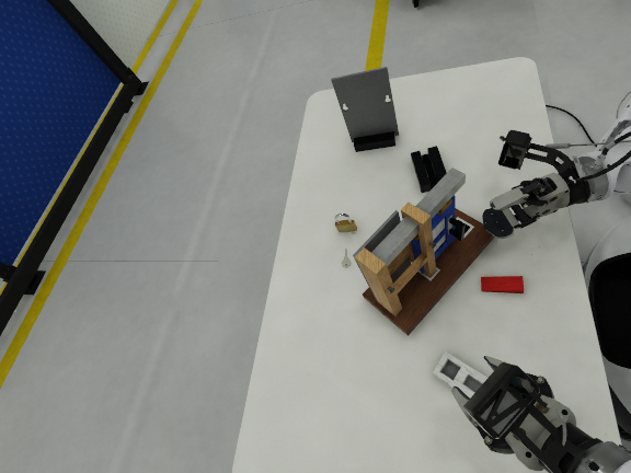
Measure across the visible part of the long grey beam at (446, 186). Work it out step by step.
Physical span ≈ 8.6 cm
Endpoints: (424, 211), (461, 171)
Span in pixels = sqrt((461 - 424)^2 + (211 - 171)^2) = 54 px
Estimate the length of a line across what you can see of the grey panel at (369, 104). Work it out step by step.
Physical span ≈ 11.8 cm
Endpoints: (341, 110), (393, 100)
Span in pixels = sqrt((393 - 341)^2 + (110 - 100)^2) = 53 px
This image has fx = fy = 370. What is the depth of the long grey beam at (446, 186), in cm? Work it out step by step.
Distance from the camera = focal length * physical span / span in pixels = 370 * 8.6 / 54 = 58.9 cm
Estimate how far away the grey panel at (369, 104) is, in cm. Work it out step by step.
Distance from the camera = focal length * physical span / span in pixels = 370 * 11.8 / 53 = 82.4 cm
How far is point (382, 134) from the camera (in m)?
0.890
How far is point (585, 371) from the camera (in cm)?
56.3
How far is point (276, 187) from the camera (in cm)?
178.5
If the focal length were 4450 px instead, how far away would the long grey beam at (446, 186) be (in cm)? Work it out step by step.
Distance from the camera = focal length * physical span / span in pixels = 4450 * 8.6 / 54 = 708.7 cm
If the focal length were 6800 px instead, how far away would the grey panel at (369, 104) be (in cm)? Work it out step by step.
Distance from the camera = focal length * physical span / span in pixels = 6800 * 11.8 / 53 = 1514.0 cm
